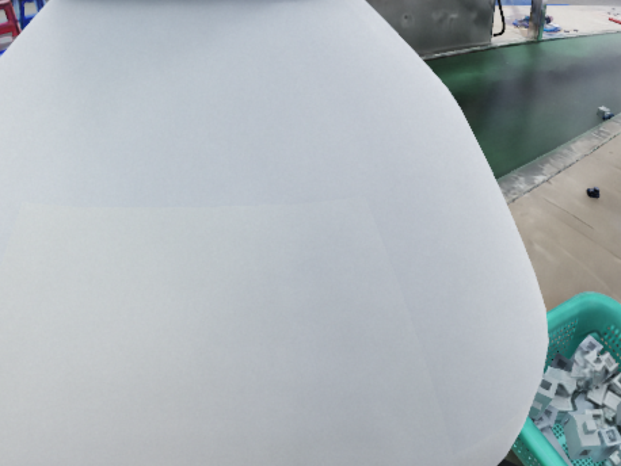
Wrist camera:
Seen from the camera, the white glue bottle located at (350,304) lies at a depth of 0.03m.
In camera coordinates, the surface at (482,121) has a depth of 0.76m.
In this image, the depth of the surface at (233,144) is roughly 0.03m.
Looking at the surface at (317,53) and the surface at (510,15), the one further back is the surface at (510,15).
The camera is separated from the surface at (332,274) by 0.03m.
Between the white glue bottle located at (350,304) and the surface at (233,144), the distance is 0.01m.
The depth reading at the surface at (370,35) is 0.03m.
